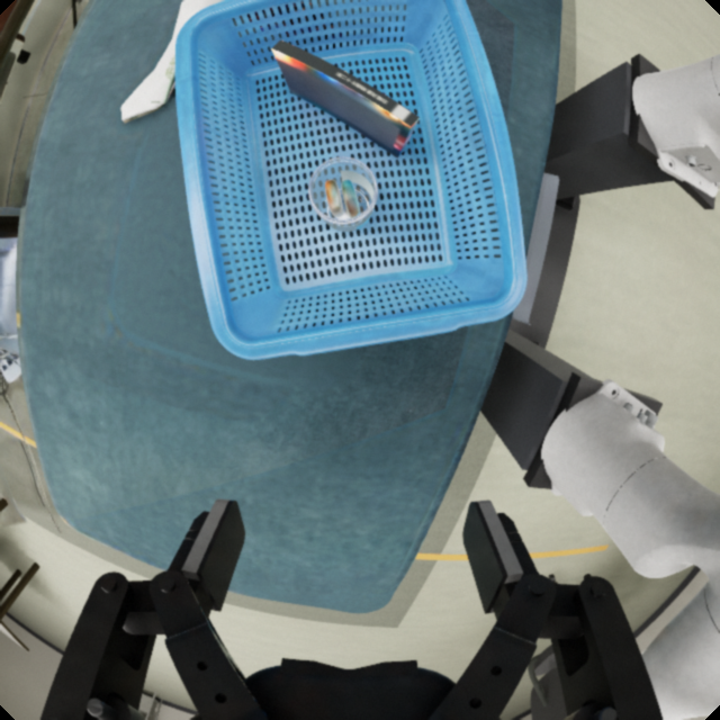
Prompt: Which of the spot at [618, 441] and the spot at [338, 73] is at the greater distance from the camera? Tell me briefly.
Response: The spot at [618, 441] is deeper.

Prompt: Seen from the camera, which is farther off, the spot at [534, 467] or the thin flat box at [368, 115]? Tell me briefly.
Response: The spot at [534, 467] lies farther out.

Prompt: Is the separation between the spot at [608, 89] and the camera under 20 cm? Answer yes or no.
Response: no

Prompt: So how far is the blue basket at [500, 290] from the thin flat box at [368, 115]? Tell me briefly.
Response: About 19.1 cm apart.

